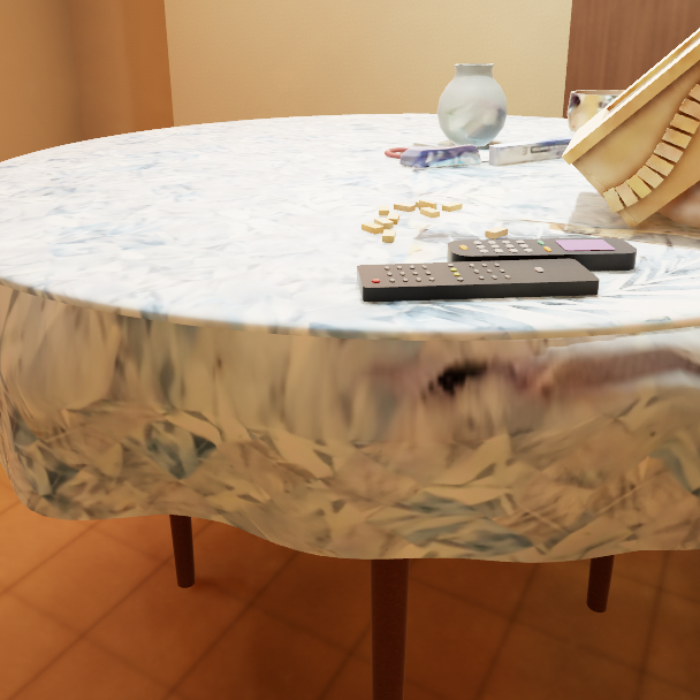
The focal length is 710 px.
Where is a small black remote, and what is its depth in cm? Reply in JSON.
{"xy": [482, 250], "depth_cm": 53.0}
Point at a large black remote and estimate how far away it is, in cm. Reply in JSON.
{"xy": [421, 287], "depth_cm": 47.2}
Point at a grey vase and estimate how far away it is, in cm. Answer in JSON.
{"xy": [473, 106], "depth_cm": 103.3}
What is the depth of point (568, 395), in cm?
42.6
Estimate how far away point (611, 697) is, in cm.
100.8
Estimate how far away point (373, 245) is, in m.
0.599
